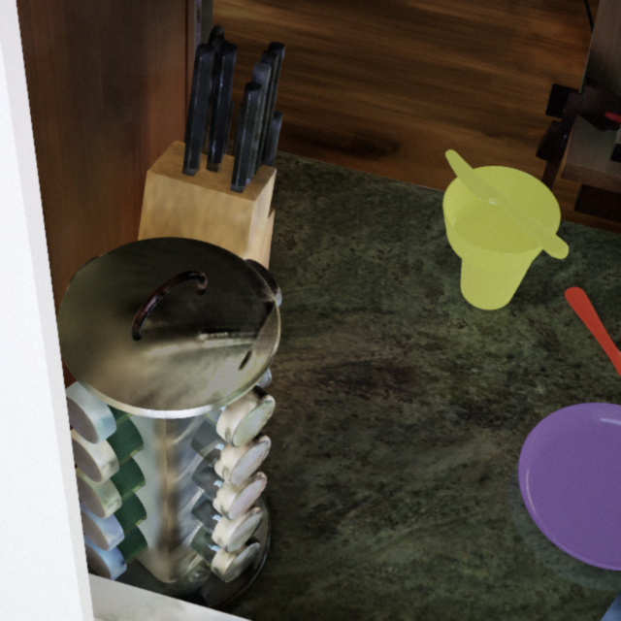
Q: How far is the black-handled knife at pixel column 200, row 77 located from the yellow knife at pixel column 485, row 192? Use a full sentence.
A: A string stretched from the black-handled knife at pixel column 200, row 77 to the yellow knife at pixel column 485, row 192 would measure 34.0 cm.
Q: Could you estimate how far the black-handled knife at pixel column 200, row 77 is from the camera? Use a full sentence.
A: Seen from the camera, the black-handled knife at pixel column 200, row 77 lies at a depth of 115.0 cm.
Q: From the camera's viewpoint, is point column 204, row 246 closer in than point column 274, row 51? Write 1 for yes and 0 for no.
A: 1
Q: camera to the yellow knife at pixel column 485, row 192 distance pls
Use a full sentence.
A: The yellow knife at pixel column 485, row 192 is at a depth of 133.1 cm.
